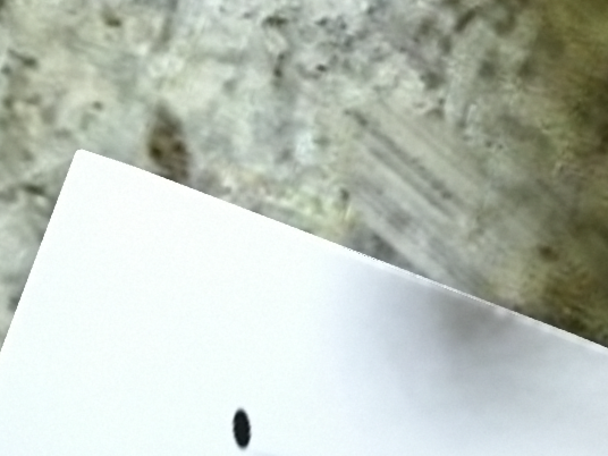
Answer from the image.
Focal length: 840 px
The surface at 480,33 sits 0.18 m from the camera.
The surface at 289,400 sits 0.13 m from the camera.
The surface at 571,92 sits 0.18 m from the camera.
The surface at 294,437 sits 0.13 m from the camera.
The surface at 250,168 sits 0.18 m from the camera.
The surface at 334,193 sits 0.18 m from the camera.
